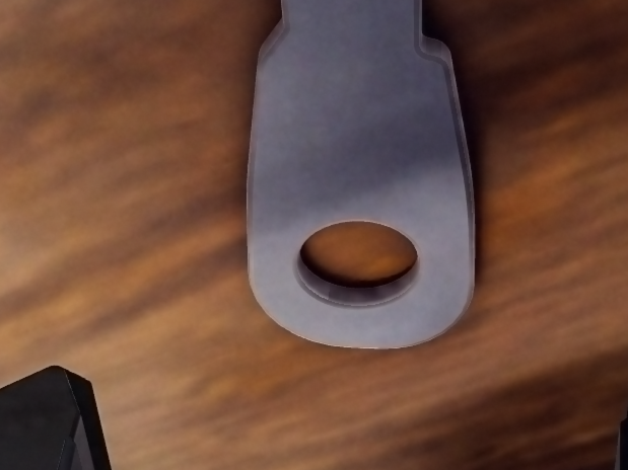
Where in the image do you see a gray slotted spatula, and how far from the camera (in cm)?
(364,54), 14.1 cm

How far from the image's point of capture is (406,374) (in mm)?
176

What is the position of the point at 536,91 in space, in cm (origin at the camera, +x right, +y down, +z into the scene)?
(2.1, -1.4, 14.7)

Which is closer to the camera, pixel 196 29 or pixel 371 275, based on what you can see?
pixel 196 29

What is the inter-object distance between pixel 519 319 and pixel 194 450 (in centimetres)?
4.5

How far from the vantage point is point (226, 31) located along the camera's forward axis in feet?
0.47

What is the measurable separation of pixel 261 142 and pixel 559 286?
3.8 cm

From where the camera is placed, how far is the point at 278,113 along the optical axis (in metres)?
0.15

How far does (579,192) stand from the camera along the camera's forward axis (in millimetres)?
156

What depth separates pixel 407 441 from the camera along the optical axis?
0.18 meters

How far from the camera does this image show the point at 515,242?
161 mm

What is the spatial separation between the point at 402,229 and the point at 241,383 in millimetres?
34

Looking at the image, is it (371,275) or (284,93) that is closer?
(284,93)

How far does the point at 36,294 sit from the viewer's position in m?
0.17

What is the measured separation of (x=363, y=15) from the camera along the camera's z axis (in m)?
0.14

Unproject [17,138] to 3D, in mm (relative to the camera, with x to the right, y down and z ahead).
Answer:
(-29, -10, 155)

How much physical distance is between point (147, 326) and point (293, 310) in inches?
0.73

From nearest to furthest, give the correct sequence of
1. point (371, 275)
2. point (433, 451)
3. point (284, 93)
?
point (284, 93) < point (371, 275) < point (433, 451)
